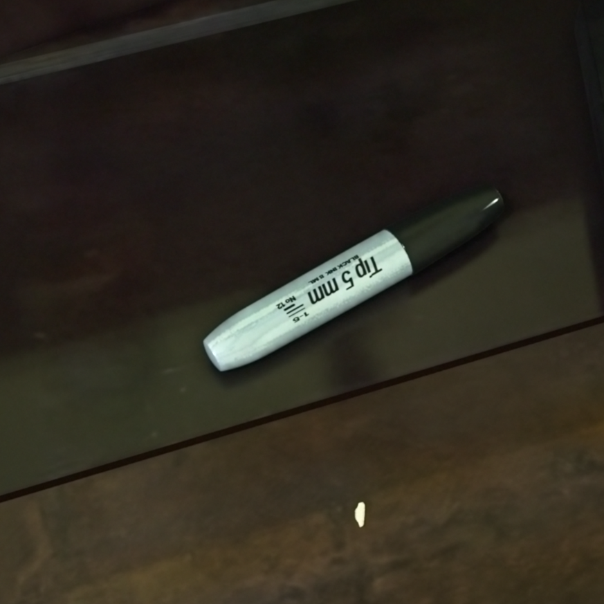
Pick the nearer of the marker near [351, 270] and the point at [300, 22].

It looks like the marker near [351, 270] is nearer.

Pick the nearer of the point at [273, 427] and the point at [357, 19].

It looks like the point at [273, 427] is nearer.

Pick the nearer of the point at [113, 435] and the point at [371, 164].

It looks like the point at [113, 435] is nearer.

